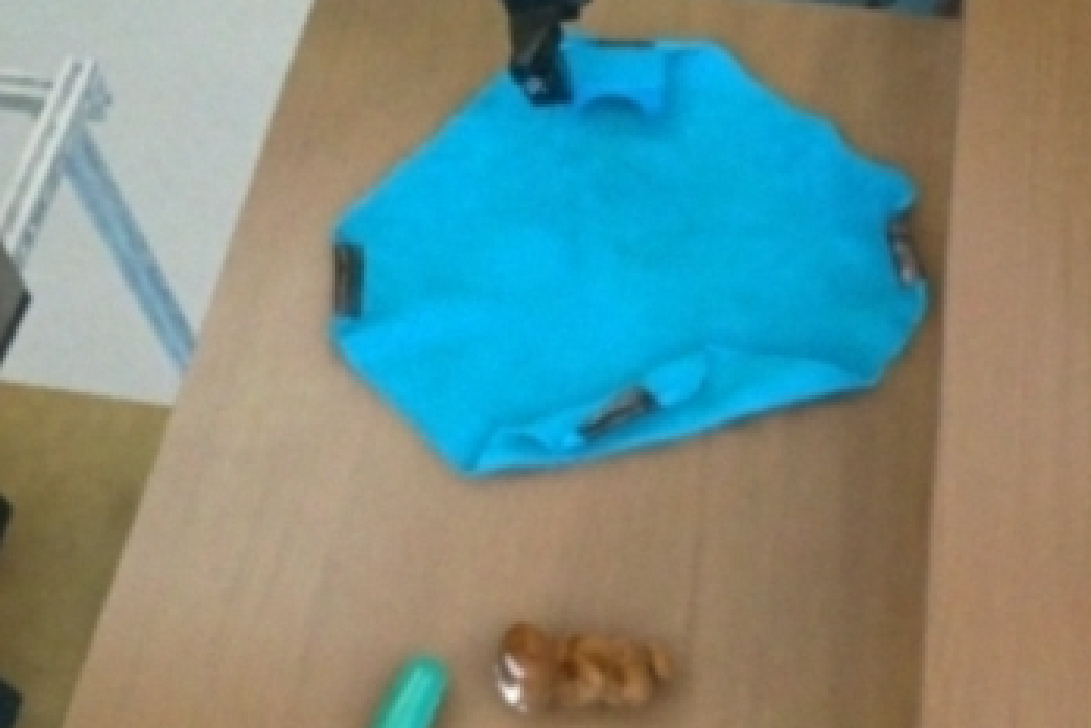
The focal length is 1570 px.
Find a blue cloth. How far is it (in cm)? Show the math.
Position in the image: (753, 205)
Endpoints: (336, 301), (896, 171)
Span in pixels = sqrt((896 - 336)^2 + (301 - 171)^2) = 575 px
Physical span ≈ 33.5 cm
Depth = focal length * physical span / span in pixels = 1570 * 33.5 / 575 = 91.5 cm
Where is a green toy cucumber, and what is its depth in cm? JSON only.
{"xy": [424, 679], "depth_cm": 75.1}
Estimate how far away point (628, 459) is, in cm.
83.8
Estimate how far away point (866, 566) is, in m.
0.805
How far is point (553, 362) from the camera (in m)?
0.865
